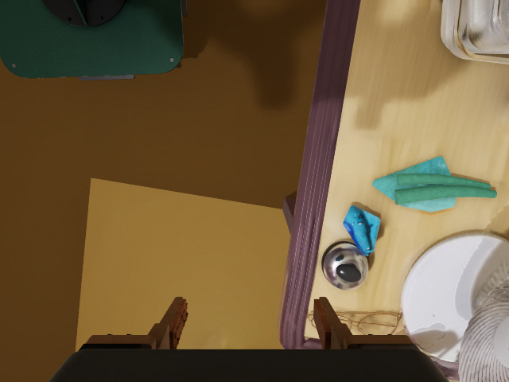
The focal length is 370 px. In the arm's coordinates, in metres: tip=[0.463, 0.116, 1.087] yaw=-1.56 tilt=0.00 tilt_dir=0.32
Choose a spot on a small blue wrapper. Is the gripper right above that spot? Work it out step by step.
Small blue wrapper: at (360, 232)
Spot straight below the gripper: (254, 152)
Gap right in the image ≈ 0.161 m
Gap up in the image ≈ -0.059 m
Image right, in the arm's axes = (cos(yaw), sin(yaw)) = (cos(-1.56), sin(-1.56)) = (0.011, -1.000)
Image up, in the arm's axes = (-sin(yaw), cos(yaw)) = (1.000, 0.011)
Move = gap right × image right + gap up × image up = 0.161 × (0.011, -1.000) + (-0.059) × (1.000, 0.011) = (-0.057, -0.162) m
Target = tip + move = (0.463, 0.116) + (-0.057, -0.162) = (0.406, -0.046) m
Distance to move = √((-0.057)² + (-0.162)²) = 0.172 m
Lined up (within 0.02 m)? 0.172 ≥ 0.02, so no
